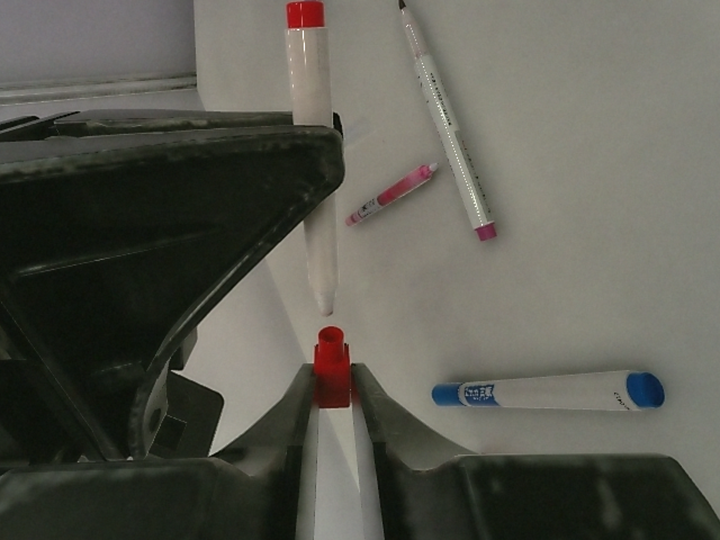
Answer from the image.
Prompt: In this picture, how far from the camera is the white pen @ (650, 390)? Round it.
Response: About 15 centimetres.

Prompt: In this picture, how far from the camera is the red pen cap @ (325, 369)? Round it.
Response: About 13 centimetres.

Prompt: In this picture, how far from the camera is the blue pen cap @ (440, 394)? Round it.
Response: About 26 centimetres.

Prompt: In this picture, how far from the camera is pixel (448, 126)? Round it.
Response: About 19 centimetres.

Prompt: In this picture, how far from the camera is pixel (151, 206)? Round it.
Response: About 9 centimetres.

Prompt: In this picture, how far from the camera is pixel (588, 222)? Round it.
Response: About 16 centimetres.

